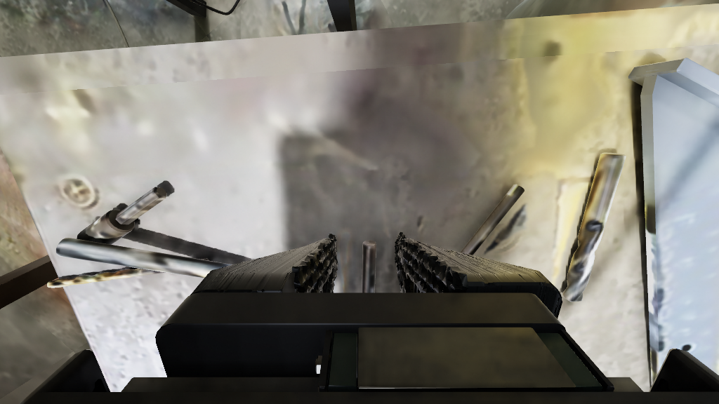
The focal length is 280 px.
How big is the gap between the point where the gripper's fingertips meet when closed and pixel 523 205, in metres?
0.078

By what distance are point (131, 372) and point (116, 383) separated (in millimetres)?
15

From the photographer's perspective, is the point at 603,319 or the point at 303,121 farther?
the point at 603,319

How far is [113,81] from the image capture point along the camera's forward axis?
4.75 inches

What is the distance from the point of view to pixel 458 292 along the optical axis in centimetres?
6.0

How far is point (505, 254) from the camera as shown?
0.471ft

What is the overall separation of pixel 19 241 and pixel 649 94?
1.798 metres

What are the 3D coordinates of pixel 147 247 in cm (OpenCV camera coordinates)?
(-10.8, 2.3, 14.5)

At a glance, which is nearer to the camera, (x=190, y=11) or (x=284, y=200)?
(x=284, y=200)

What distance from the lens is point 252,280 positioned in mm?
58

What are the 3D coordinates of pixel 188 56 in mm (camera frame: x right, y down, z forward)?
(-71, -61, 117)

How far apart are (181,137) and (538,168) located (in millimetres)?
163

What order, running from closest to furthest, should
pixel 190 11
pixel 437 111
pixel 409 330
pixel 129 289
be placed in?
1. pixel 409 330
2. pixel 437 111
3. pixel 129 289
4. pixel 190 11

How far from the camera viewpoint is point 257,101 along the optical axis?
122 millimetres

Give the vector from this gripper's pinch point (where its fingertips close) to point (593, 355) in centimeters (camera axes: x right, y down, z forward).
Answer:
(13.1, 6.6, 2.5)

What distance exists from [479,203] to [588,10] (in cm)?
54.7

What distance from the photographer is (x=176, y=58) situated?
11.8cm

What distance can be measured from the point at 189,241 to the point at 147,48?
8.8 centimetres

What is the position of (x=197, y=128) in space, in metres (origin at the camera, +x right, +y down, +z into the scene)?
(-0.072, -0.033, 0.126)

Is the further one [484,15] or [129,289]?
[484,15]

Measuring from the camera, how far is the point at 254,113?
0.124 m

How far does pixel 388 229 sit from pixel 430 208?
2.3 cm

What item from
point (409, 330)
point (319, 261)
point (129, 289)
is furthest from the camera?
point (129, 289)

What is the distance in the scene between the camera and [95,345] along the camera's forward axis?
0.540 feet

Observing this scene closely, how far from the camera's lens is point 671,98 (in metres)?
0.109

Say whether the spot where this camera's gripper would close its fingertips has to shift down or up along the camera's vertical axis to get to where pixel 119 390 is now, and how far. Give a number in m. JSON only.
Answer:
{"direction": "down", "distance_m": 0.094}

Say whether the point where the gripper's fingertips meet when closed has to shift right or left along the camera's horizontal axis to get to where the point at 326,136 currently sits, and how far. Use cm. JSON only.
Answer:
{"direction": "left", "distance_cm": 1.8}
